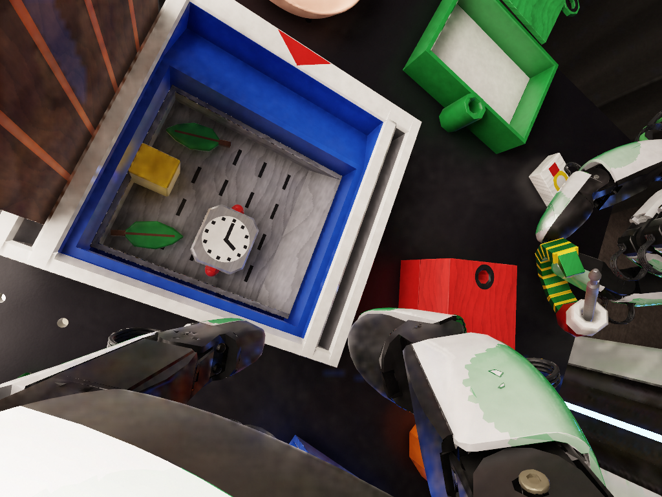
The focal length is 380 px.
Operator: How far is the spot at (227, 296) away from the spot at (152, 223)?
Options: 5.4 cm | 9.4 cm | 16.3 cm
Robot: 5.4 cm
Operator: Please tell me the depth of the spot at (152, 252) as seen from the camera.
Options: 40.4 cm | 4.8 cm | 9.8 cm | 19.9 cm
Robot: 19.9 cm
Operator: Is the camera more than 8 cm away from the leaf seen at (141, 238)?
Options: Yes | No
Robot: Yes
